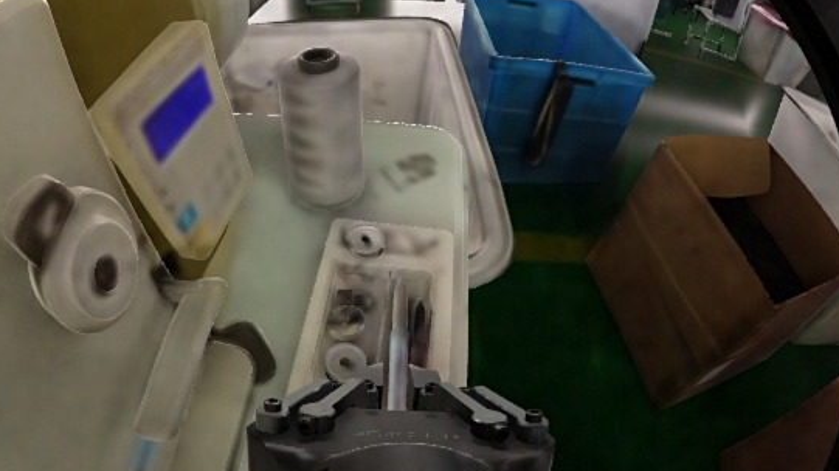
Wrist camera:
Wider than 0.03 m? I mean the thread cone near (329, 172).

Yes.

